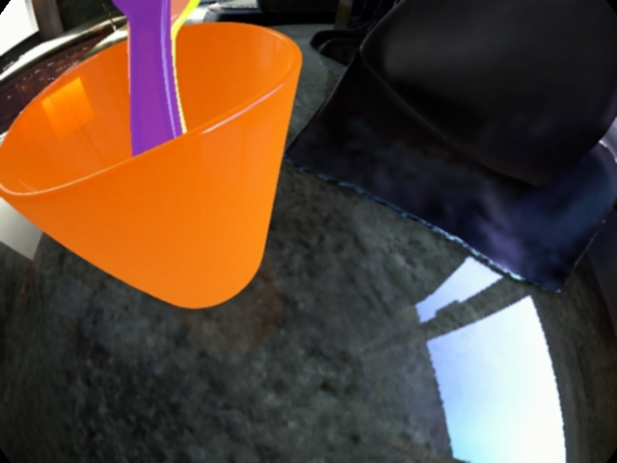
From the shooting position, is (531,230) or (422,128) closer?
(531,230)

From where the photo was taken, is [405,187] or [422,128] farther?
[422,128]

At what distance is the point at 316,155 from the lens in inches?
5.83

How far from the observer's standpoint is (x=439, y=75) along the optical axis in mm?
124

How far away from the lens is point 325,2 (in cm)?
32.0

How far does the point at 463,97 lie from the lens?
0.381 feet

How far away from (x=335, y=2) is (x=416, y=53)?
0.346m

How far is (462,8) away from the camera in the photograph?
0.296ft

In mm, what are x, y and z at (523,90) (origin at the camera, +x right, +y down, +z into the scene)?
(104, -68, 82)

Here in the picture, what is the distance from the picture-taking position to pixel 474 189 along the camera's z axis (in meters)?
0.148

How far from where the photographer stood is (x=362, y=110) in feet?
0.558

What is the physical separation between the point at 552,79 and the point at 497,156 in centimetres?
5.7

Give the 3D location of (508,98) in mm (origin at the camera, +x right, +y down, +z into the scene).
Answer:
(101, -67, 92)

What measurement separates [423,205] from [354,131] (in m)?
0.066

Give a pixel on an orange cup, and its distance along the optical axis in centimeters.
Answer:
(199, 181), 3.4 centimeters

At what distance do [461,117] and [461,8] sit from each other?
0.069 metres

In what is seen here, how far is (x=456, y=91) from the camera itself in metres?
0.118

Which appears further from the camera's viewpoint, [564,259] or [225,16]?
[225,16]
